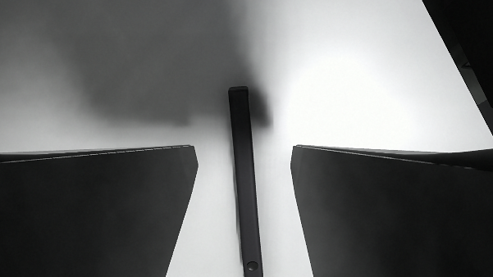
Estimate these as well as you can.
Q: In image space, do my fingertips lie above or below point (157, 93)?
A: Below.
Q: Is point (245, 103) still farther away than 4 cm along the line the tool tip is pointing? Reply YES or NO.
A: NO.
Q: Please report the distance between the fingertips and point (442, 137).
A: 10.0 cm.
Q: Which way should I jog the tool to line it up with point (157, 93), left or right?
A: Left.
